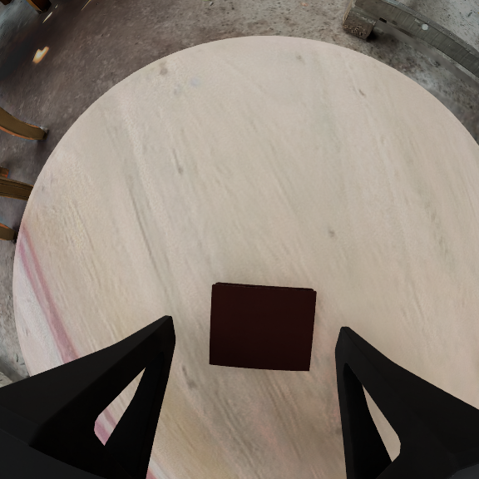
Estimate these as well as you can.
Q: In 3D, how far are the fingertips from the dark red square block? Measure in centimeters. Round it.
A: 1 centimetre
Q: Follow the gripper's pointing line: does it get within 4 centimetres of the point at (121,209)?
a) No
b) Yes
A: a
Q: Does the TCP fall short of the point at (226,101) after 4.2 centimetres along its heading?
a) No
b) Yes
A: b
